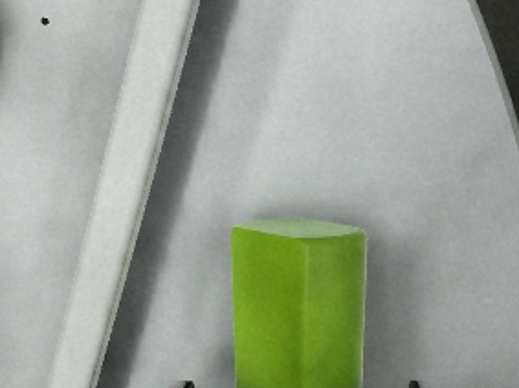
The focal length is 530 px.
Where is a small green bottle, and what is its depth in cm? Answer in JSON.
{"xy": [283, 273], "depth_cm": 15.5}
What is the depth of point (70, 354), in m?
0.169
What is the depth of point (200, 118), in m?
0.181
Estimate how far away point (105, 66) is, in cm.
17.2
